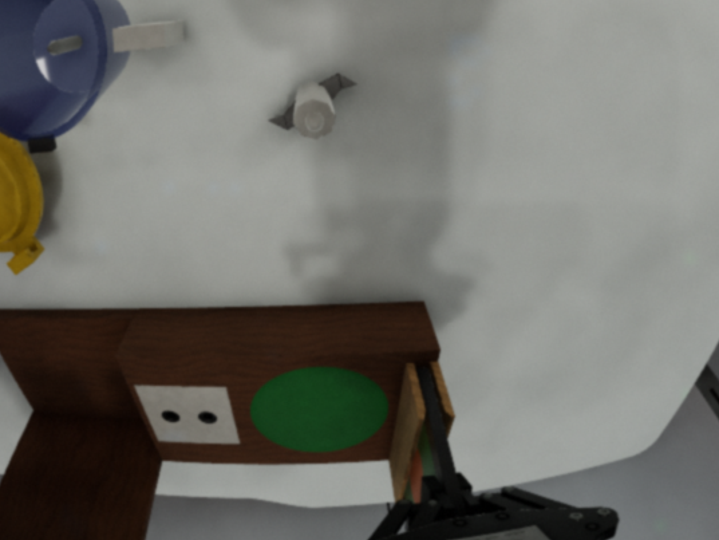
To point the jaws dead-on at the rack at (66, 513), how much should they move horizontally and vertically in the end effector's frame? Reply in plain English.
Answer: Shift 8.2 in to the left and 2.0 in down.
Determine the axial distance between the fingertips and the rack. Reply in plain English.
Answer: Around 1.8 in to go.
